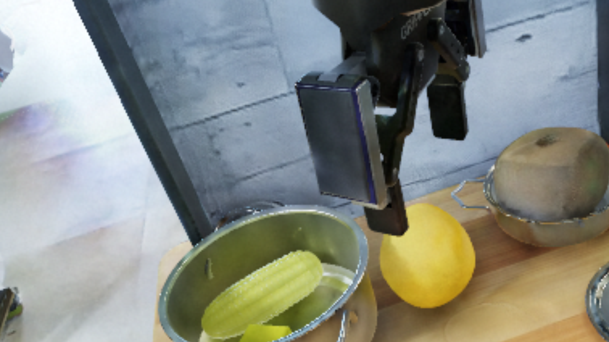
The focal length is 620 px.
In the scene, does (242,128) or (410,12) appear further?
(242,128)

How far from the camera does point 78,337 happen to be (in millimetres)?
1430

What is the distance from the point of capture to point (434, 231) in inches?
14.70

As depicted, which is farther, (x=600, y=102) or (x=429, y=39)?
(x=600, y=102)

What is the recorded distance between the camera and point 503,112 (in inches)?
19.03

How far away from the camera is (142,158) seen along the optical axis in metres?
2.15

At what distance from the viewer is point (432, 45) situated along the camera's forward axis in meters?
0.32

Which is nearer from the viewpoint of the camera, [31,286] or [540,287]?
[540,287]

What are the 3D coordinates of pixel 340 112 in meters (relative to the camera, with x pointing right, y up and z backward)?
(0.015, 0.024, -0.259)

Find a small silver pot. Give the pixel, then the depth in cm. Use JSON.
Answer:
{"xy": [532, 231], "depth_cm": 40.9}

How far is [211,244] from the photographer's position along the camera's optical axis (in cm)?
43.4

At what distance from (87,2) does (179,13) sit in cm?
6.6

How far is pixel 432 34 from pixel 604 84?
242mm

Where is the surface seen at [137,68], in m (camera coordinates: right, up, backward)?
(-0.110, 0.067, -0.428)

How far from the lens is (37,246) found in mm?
1844

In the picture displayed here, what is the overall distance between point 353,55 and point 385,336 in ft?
0.64

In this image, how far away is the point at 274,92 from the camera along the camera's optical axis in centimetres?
45.2

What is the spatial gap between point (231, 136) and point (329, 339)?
0.595 feet

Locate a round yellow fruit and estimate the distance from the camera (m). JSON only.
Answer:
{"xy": [414, 262], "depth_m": 0.373}

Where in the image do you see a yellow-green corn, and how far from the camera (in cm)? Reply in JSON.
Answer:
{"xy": [290, 273], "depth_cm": 42.3}
